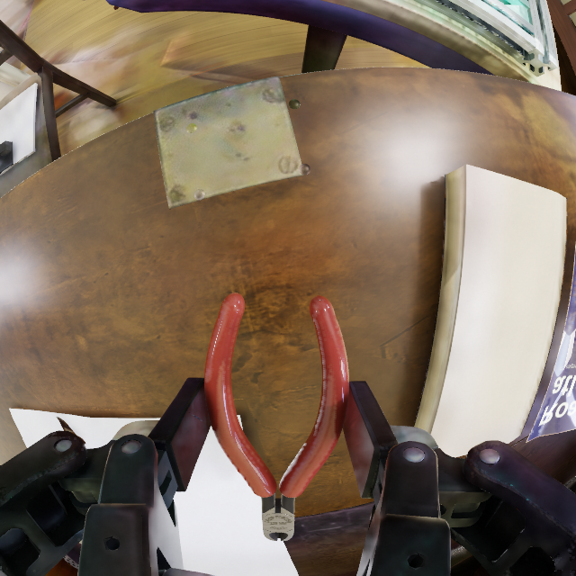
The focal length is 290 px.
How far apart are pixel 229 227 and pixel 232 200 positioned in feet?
0.051

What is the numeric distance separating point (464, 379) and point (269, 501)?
129mm

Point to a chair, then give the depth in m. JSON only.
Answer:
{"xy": [31, 164], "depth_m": 0.418}

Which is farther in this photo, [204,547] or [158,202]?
[204,547]

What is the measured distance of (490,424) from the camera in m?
0.155

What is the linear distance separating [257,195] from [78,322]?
0.497 ft

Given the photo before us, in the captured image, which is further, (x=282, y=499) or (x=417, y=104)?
(x=417, y=104)

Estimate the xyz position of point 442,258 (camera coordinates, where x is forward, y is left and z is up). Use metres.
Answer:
(0.162, -0.096, 0.018)

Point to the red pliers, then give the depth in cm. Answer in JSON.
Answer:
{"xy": [230, 437], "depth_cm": 9.1}

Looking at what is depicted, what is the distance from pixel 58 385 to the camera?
0.175 meters

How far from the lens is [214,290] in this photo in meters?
0.164

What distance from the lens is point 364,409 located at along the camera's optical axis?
7.8cm

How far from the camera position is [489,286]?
13.8 centimetres

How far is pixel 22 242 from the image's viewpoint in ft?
0.508

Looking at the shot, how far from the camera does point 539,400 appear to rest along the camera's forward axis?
188 millimetres

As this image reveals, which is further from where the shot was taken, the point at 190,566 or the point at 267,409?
the point at 190,566

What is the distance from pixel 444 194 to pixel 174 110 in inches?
6.87

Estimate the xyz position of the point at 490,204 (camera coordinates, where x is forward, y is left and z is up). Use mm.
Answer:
(129, -112, 46)

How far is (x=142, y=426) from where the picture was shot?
0.070 m
